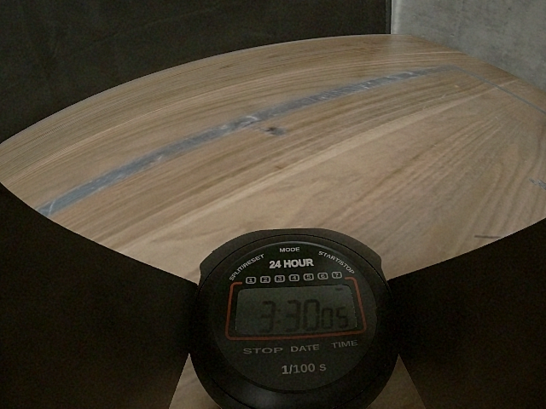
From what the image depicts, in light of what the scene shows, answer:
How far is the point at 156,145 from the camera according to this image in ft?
0.69

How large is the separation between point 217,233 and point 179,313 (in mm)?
81

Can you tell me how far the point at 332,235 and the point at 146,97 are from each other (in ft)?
1.00

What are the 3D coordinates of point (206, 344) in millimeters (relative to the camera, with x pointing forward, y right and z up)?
(63, -17, -35)

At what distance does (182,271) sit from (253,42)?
462 millimetres

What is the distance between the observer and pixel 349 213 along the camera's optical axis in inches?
5.84

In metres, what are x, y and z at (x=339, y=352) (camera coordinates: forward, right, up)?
(0.060, 0.016, -0.036)

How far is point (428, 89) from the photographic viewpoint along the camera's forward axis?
290mm

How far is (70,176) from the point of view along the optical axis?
0.19 m

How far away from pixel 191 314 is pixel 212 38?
467mm

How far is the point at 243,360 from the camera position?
60mm

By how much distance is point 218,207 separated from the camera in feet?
0.51

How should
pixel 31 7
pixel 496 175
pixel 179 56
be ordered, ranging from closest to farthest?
1. pixel 496 175
2. pixel 31 7
3. pixel 179 56

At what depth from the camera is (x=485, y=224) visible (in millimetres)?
135

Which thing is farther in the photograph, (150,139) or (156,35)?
(156,35)

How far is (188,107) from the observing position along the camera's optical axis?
10.31 inches

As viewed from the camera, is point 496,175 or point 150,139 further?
point 150,139
